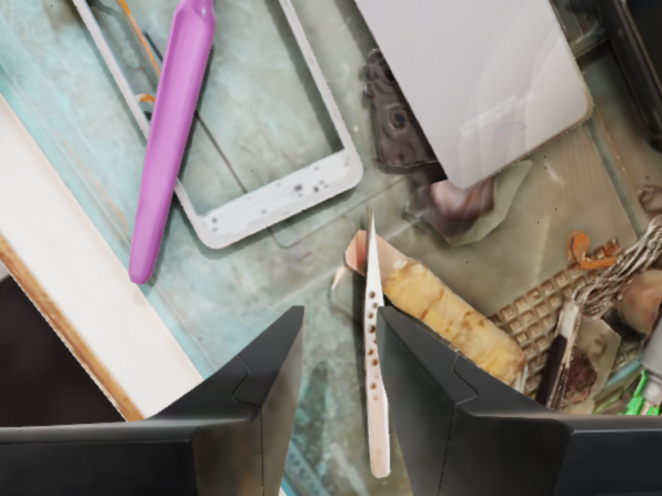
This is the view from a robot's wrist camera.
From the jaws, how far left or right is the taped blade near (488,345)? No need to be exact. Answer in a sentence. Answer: Measured left/right from the fingertips, the taped blade near (488,345) sits 7cm to the right.
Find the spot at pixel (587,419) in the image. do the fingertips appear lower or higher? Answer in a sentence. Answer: The fingertips are higher in the image.
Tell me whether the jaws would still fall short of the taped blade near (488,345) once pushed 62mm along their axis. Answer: No
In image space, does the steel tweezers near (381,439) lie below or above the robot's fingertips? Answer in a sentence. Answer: In the frame, the steel tweezers near (381,439) is below the robot's fingertips.
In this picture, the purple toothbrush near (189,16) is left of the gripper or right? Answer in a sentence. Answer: Relative to the gripper, the purple toothbrush near (189,16) is on the left.
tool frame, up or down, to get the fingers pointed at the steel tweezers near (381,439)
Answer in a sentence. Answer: To aim directly at the steel tweezers near (381,439), the end effector must shift, in its own frame, down.
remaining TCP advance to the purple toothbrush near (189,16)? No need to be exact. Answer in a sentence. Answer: The remaining forward travel before the fingers are even with the purple toothbrush near (189,16) is 5cm.
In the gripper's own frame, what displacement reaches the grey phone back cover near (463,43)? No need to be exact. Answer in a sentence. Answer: The hand-frame displacement from the fingertips to the grey phone back cover near (463,43) is 5cm to the right, 9cm up and 6cm forward.
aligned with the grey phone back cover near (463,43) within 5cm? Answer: No
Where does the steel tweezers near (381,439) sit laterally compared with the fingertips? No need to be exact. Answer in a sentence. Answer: Measured sideways from the fingers, the position of the steel tweezers near (381,439) is 2cm to the right.
